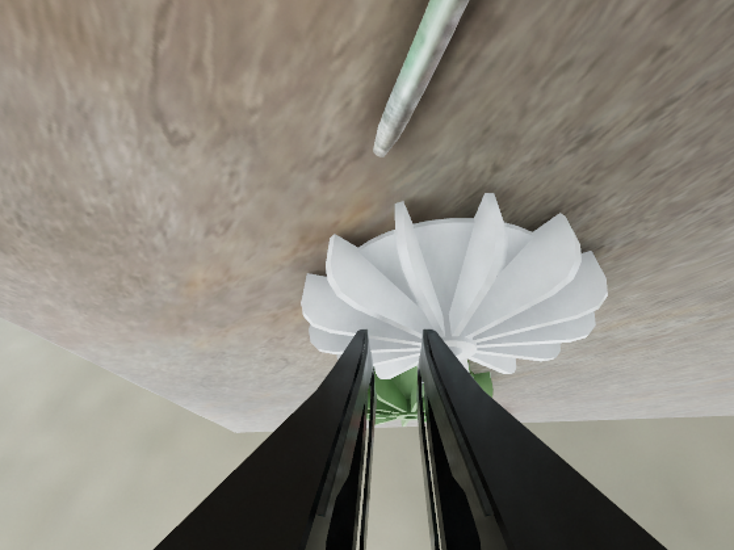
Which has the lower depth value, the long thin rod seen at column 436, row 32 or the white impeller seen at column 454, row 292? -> The long thin rod.
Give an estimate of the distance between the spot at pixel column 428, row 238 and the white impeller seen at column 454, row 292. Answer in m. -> 0.022 metres.
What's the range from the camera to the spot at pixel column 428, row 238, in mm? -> 85 millimetres.
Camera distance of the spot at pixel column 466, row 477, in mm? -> 42 millimetres.
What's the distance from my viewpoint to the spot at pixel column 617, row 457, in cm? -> 87.2 centimetres.
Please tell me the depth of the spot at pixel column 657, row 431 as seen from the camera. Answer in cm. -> 87.6 centimetres.
